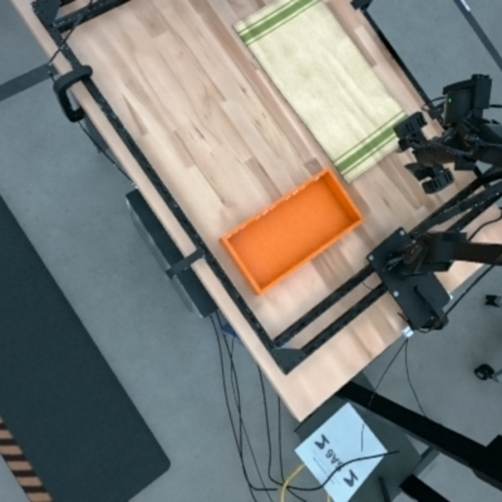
**In this image, is the box narrower than 4in?**
no

**Determine the distance from the tea towel at <336, 70> to the box at <306, 221>. Answer in inches.**
Just about 16in.

**What's the depth of the tea towel in this frame? Answer in inches.**
Estimated at 36in.

